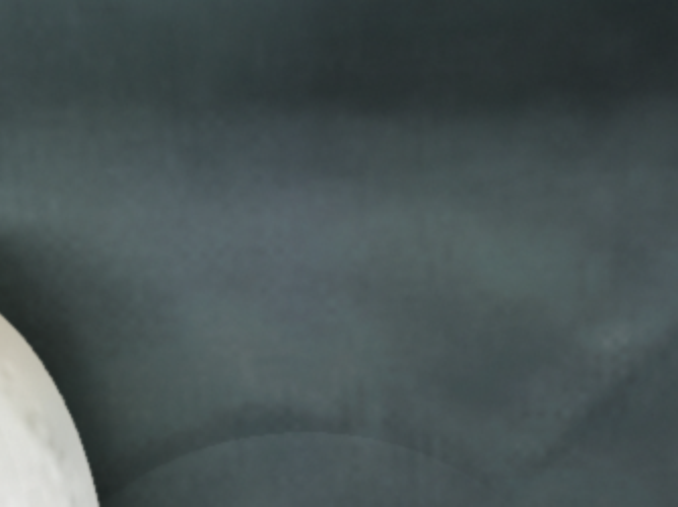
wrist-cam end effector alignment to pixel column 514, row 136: Right: 3.9 centimeters, then up: 0.4 centimeters.
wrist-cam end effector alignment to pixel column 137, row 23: Left: 1.8 centimeters, then up: 2.1 centimeters.
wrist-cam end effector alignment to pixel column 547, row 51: Right: 4.3 centimeters, then up: 1.7 centimeters.
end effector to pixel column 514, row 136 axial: 8.1 centimeters.
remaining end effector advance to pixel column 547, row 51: 8.1 centimeters.
